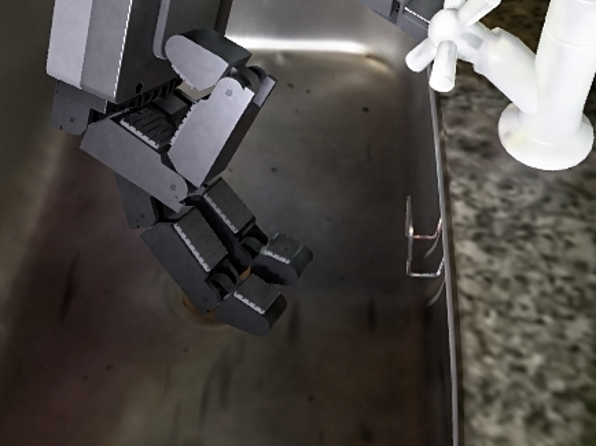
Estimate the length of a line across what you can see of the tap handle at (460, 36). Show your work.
Physical size ~ 2.7 cm
Endpoints: (430, 20), (481, 47)
Apparent size = sqrt((481 - 430)**2 + (47 - 20)**2) = 58 px
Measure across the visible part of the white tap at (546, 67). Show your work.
Physical size ~ 5.6 cm
Endpoints: (475, 55), (594, 76)
Apparent size = sqrt((594 - 475)**2 + (76 - 55)**2) = 121 px
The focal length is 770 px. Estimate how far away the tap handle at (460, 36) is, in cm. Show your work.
Distance from the camera = focal length * physical size / apparent size = 770 * 2.7 / 58 = 35.8 cm
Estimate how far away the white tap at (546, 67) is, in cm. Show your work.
Distance from the camera = focal length * physical size / apparent size = 770 * 5.6 / 121 = 35.6 cm
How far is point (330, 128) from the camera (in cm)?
60.7
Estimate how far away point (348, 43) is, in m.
0.650
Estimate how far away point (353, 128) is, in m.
0.608
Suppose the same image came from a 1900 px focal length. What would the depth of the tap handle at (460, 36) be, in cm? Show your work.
Distance from the camera = focal length * physical size / apparent size = 1900 * 2.7 / 58 = 88.4 cm
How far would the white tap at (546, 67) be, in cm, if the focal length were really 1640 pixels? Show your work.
Distance from the camera = focal length * physical size / apparent size = 1640 * 5.6 / 121 = 75.9 cm
